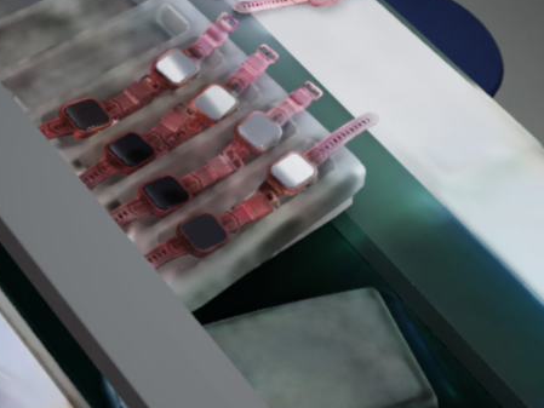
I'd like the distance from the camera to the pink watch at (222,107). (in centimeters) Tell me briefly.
Depth: 119.8 cm.
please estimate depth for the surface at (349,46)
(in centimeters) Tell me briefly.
It's about 140.2 cm away.
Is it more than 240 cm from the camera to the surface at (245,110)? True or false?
False.
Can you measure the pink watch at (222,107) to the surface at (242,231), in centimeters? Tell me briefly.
Roughly 15.8 cm in a straight line.
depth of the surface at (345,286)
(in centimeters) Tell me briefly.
The camera is 116.1 cm from the surface at (345,286).
